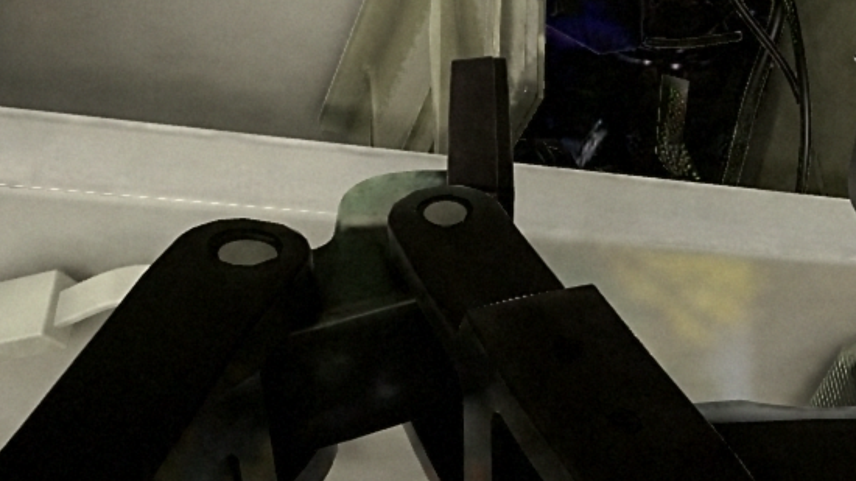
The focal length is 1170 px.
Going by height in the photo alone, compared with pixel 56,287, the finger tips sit higher.
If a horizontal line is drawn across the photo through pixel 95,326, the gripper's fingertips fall above it.
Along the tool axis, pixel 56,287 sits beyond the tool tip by 0.038 meters.
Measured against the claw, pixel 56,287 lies left.
